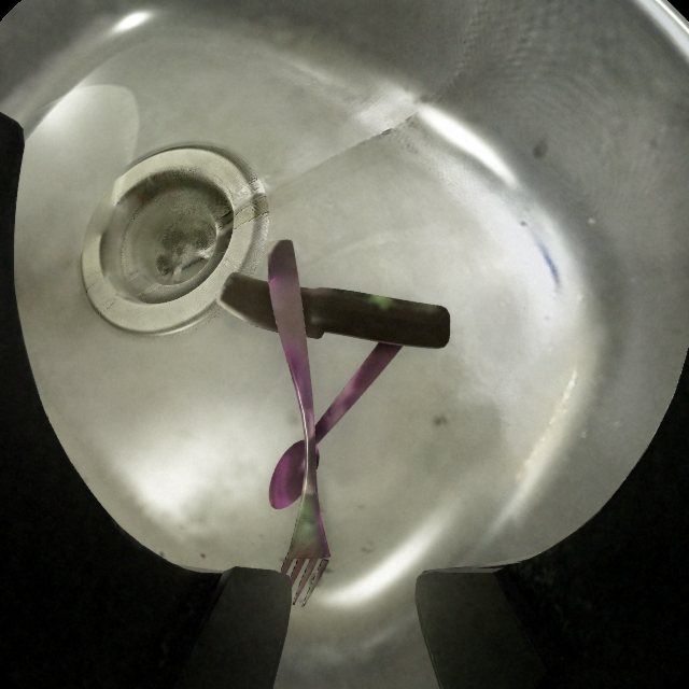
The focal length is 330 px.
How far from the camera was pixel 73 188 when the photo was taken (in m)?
0.15

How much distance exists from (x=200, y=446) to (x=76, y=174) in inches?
8.19

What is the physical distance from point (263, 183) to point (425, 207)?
3.68 inches

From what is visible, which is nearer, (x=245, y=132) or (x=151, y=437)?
(x=151, y=437)

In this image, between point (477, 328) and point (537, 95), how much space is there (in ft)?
0.45

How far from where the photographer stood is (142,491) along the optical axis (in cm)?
14.0

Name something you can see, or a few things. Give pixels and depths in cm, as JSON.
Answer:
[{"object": "fork", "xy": [311, 519], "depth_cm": 14.0}, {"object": "knife", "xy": [354, 322], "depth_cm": 14.9}, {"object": "spoon", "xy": [343, 405], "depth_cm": 15.2}]

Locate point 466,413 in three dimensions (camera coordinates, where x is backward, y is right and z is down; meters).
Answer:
(-0.160, 0.064, 0.036)

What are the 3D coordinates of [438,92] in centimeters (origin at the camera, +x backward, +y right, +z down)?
(-15.2, 5.8, -15.4)

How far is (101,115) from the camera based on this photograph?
15.6 cm

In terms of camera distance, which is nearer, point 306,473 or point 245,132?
point 306,473

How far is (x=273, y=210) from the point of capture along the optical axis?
0.543 ft

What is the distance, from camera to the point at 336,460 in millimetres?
154

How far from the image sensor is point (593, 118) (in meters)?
0.10

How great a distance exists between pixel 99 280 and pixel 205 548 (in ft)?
0.54

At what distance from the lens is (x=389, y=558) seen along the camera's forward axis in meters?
0.15

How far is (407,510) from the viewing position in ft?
0.50

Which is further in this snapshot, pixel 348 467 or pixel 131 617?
pixel 348 467
